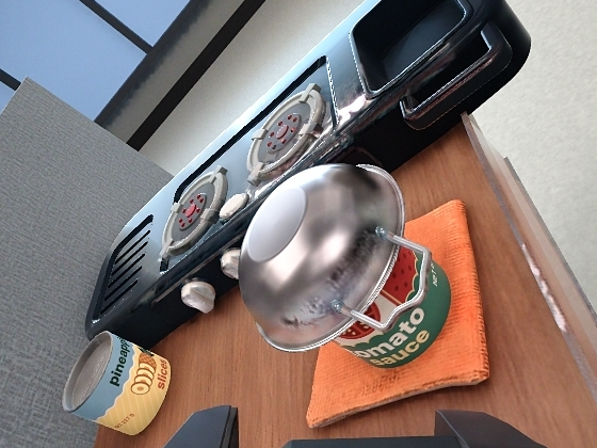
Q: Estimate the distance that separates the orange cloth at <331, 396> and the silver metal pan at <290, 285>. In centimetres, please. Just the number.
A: 9.8
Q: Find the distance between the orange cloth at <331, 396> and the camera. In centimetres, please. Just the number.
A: 29.3
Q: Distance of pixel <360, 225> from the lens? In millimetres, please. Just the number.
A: 222
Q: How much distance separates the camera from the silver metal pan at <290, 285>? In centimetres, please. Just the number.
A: 22.5
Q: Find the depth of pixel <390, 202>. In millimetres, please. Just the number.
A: 235
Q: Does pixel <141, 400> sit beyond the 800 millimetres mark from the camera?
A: No
